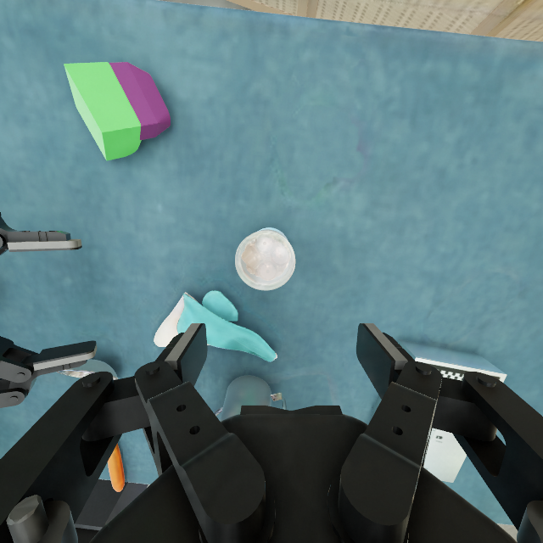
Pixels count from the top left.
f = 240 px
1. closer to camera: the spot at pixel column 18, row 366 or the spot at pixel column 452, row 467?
the spot at pixel column 18, row 366
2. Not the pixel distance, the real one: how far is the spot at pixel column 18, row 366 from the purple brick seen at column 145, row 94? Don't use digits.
twenty-seven centimetres
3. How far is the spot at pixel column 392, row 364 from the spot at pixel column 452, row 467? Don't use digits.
forty centimetres
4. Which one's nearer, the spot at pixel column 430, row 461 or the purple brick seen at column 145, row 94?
the purple brick seen at column 145, row 94
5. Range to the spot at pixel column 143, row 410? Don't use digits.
nine centimetres
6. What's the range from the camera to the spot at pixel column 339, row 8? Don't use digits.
seventy-five centimetres
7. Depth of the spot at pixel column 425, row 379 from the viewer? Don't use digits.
eight centimetres
